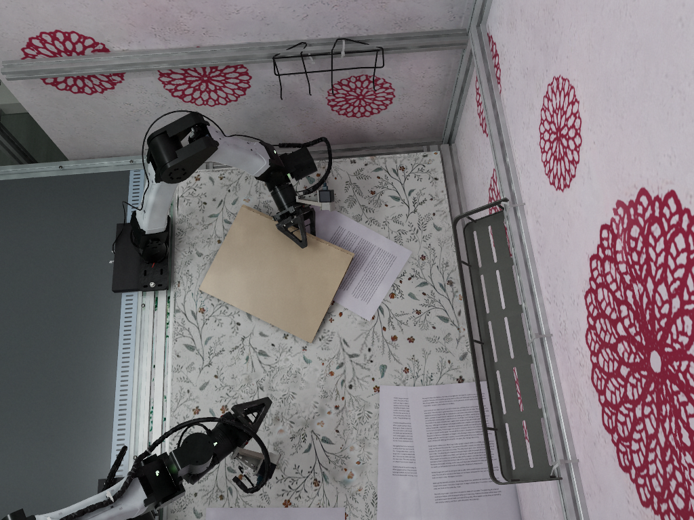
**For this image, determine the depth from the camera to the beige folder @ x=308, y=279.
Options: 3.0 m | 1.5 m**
1.5 m

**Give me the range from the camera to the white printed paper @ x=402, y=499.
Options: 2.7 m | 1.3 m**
1.3 m

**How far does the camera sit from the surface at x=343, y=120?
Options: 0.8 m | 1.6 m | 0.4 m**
1.6 m

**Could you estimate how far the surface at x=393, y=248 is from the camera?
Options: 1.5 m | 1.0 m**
1.5 m

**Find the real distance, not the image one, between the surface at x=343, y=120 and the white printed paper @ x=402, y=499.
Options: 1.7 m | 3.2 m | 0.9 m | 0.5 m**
0.9 m

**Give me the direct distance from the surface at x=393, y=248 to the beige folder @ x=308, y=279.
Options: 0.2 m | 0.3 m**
0.2 m

